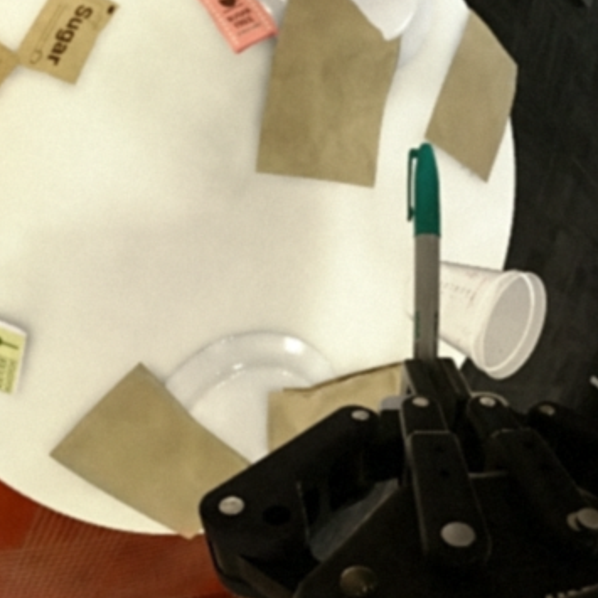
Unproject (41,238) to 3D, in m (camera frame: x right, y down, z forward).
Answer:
(-0.167, -0.043, 0.233)

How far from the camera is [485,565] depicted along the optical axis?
5.8cm

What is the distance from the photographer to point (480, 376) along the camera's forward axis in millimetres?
1715

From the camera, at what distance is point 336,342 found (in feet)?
1.20

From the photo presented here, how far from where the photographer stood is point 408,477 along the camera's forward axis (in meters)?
0.09

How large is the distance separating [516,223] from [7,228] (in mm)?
1724

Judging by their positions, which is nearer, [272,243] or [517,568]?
[517,568]

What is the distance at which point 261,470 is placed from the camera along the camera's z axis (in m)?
0.09

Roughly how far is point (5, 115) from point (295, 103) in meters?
0.20

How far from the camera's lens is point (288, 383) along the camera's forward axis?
0.34 meters

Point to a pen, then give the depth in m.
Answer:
[421, 241], 0.172 m

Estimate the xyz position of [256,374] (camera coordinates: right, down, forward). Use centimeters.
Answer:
(-3.4, 5.9, 32.2)

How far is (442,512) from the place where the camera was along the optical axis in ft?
0.21

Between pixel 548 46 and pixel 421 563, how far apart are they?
2.03 metres

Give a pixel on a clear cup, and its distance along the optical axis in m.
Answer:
(514, 300), 0.353 m

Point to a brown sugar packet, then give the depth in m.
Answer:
(66, 48), 0.203 m

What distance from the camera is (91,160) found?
23.7 centimetres

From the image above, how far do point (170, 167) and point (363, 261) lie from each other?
0.589 ft

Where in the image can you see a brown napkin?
(150, 428)

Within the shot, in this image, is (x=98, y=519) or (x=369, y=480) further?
(x=98, y=519)

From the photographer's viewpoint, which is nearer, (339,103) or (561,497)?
(561,497)
